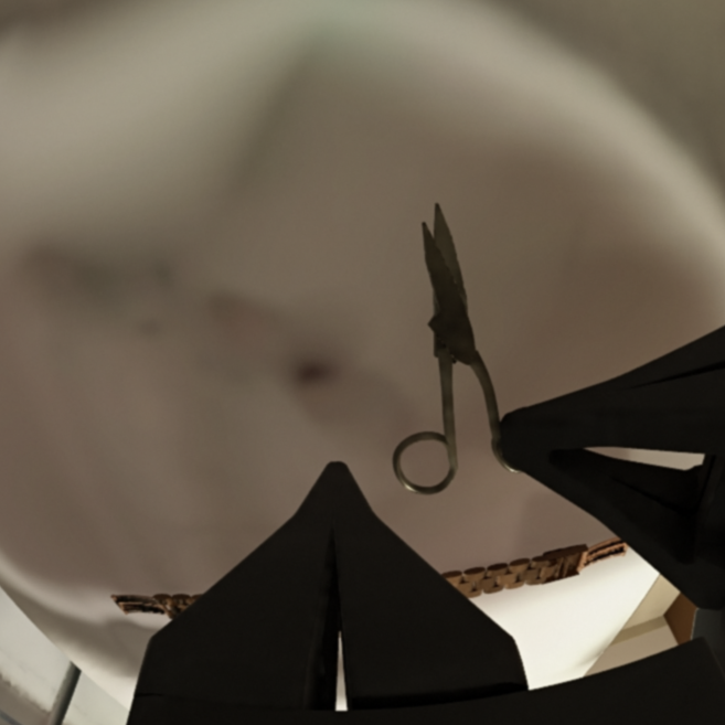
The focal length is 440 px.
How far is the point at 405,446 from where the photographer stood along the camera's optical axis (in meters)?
0.12

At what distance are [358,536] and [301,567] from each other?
1.3 centimetres

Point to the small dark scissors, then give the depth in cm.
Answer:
(438, 252), 9.3 cm

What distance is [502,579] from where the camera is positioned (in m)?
0.15

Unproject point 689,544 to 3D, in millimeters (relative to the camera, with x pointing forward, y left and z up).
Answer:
(83, -84, -45)

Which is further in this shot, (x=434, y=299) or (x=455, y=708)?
(x=434, y=299)

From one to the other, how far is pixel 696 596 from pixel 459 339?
94 millimetres

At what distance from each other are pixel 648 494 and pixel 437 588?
0.272ft

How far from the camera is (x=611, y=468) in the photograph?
0.344 feet

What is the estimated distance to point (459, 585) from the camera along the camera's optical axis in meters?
0.15

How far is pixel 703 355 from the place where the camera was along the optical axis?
0.08 m

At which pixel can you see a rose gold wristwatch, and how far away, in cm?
(521, 572), 15.1 cm

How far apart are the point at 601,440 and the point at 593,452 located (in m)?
0.02

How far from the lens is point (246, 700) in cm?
3.3

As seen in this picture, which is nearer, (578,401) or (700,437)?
(700,437)

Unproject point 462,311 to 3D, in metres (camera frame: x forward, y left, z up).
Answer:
(0.100, -0.023, 0.012)

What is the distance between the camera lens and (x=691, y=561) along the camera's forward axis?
7.8 cm

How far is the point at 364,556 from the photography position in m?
0.06

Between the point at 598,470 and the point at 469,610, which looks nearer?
the point at 469,610
